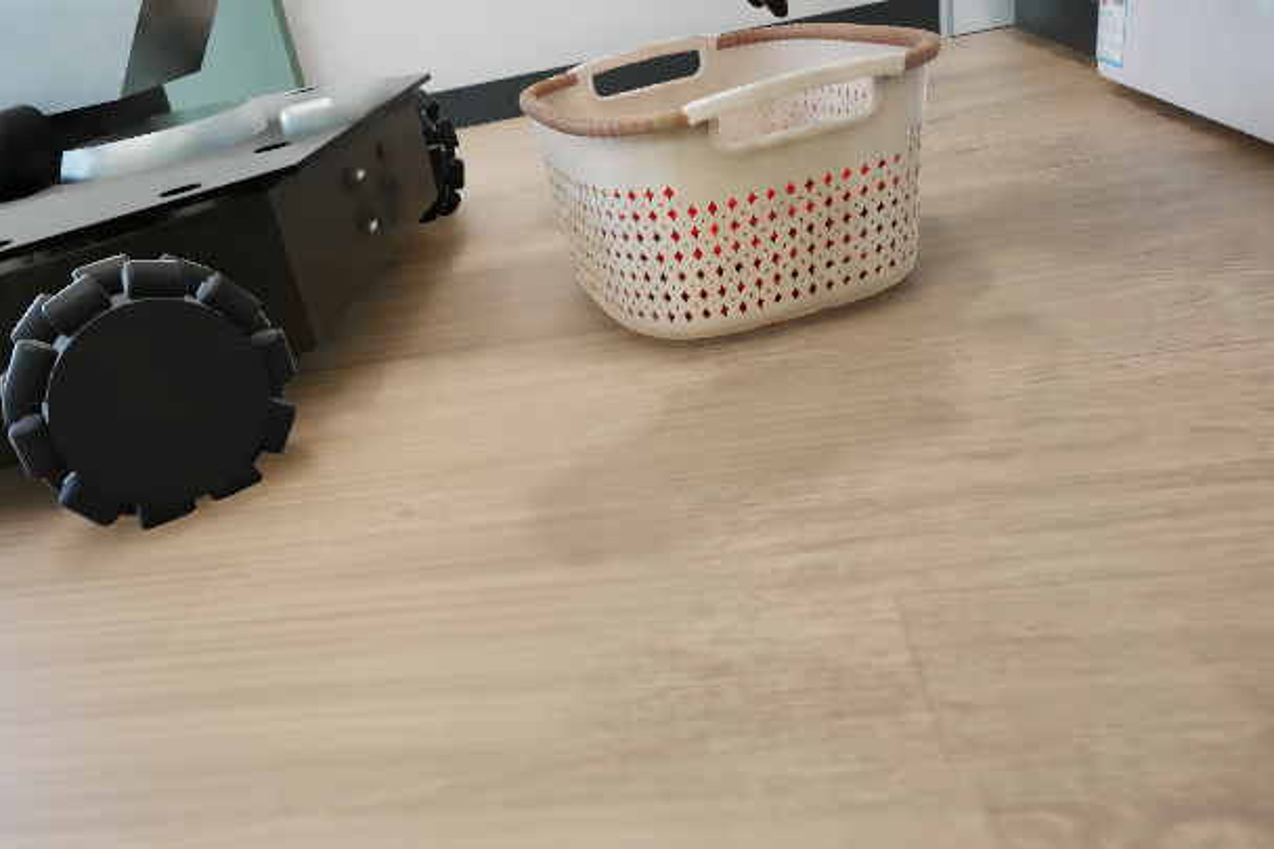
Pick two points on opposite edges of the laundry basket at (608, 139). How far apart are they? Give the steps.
Actual size ≈ 23.7 cm
Edges: (557, 214), (923, 141)
Size in pixels = √((923 − 557)² + (214 − 141)²) = 373 px
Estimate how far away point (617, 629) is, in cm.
38.4
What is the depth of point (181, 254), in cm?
57.8
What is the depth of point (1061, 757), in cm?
28.9
